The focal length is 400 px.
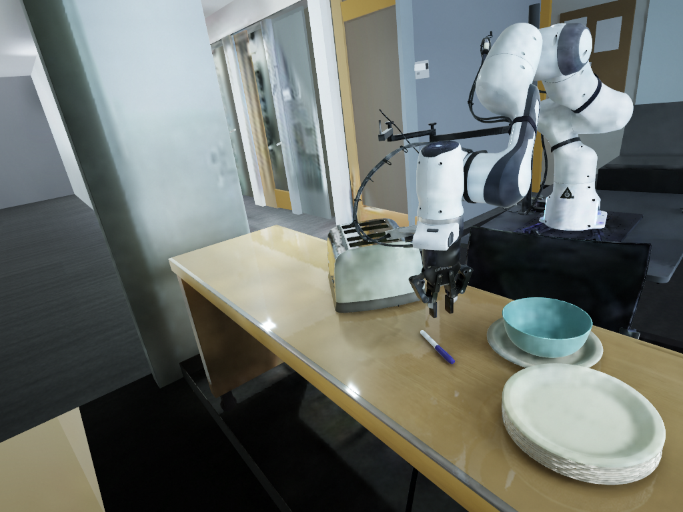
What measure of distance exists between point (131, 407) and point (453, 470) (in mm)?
1984

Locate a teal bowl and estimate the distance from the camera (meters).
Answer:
[561,337], 0.877 meters

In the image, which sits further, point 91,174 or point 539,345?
point 91,174

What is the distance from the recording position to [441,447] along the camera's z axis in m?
0.66

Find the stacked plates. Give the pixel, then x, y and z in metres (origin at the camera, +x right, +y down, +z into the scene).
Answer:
[588,476], at (0.345, 0.308, 0.559)

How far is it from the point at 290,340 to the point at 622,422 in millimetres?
693

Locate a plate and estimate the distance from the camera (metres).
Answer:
[560, 395], 0.693 metres

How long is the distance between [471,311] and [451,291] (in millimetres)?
243

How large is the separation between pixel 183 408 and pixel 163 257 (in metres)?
0.77

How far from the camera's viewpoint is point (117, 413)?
6.721 ft

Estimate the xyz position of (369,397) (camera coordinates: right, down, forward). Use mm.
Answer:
(55, 280, 793)

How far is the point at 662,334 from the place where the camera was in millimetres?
2119

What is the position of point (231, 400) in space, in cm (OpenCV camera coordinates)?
(-53.5, 70.5, 195.1)

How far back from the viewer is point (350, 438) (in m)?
1.72

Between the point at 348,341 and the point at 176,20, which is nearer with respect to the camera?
the point at 348,341

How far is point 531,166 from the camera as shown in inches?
59.24

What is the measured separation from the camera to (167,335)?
2156 mm

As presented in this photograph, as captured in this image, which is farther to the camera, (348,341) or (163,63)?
(163,63)

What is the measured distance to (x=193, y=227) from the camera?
6.953 feet

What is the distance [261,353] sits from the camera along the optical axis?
2.00 m
